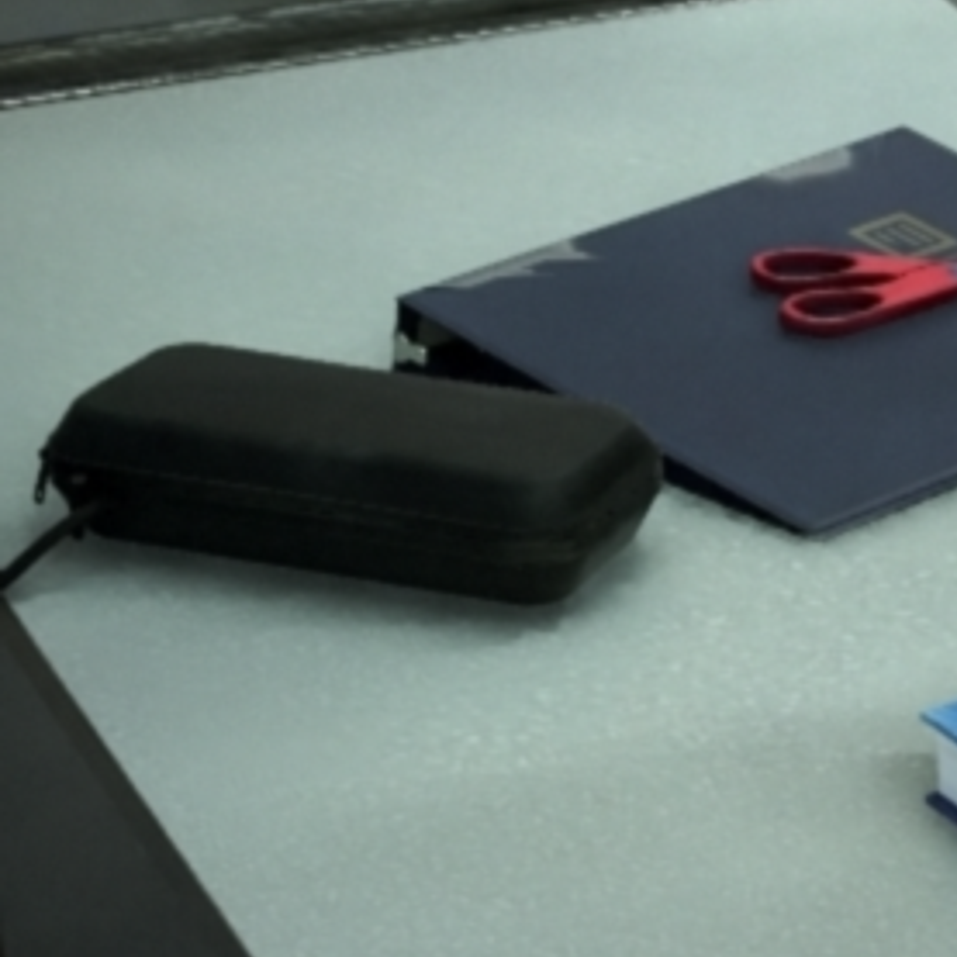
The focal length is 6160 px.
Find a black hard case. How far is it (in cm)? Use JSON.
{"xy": [402, 447], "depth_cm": 236.5}
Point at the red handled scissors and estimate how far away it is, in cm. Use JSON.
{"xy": [886, 281], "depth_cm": 260.5}
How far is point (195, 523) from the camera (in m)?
2.395
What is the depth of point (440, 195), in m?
2.789
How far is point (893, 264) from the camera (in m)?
2.612
